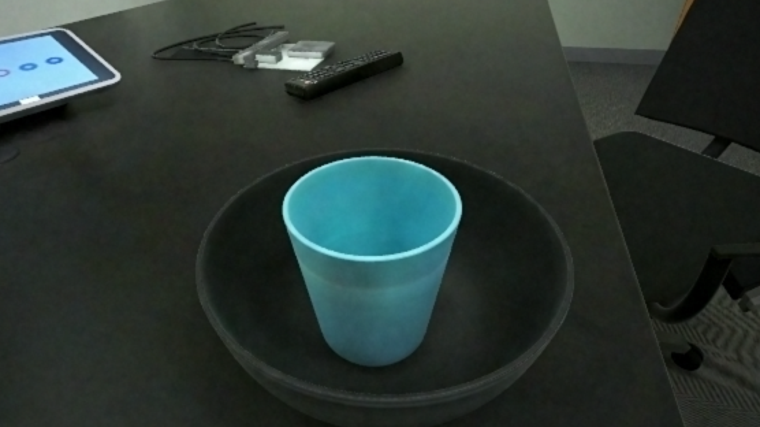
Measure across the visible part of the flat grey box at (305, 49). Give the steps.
True size ~ 7.8 cm
Edge pixels: (288, 49), (333, 49)
Apparent size = 333 - 288 = 45 px
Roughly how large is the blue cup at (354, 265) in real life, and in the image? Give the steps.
True size ~ 9.8 cm
Edge pixels: (330, 346), (388, 157)
Apparent size = sqrt((388 - 330)**2 + (346 - 157)**2) = 198 px
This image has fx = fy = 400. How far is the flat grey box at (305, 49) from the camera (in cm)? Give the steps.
Depth = focal length * true size / apparent size = 400 * 7.8 / 45 = 69.3 cm
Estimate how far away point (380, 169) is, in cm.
21.1
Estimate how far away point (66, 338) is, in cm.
23.3
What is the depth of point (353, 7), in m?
1.12
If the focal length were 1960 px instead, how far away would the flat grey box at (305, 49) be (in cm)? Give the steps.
Depth = focal length * true size / apparent size = 1960 * 7.8 / 45 = 339.7 cm
